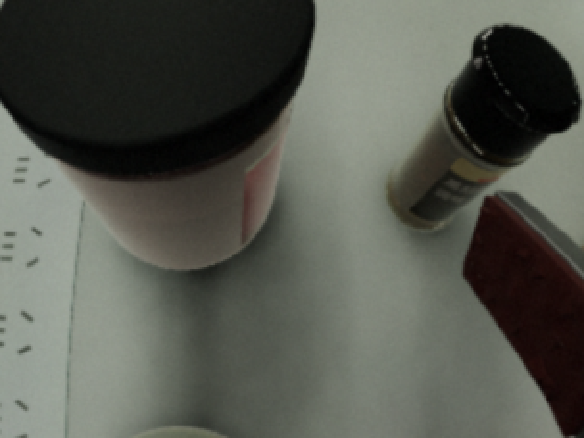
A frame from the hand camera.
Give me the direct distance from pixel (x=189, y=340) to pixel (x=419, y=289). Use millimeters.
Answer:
Estimated: 110 mm.
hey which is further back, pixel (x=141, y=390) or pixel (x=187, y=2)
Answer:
I'd go with pixel (x=141, y=390).
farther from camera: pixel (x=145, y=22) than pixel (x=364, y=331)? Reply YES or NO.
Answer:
NO
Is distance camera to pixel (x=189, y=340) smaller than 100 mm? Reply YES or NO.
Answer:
NO
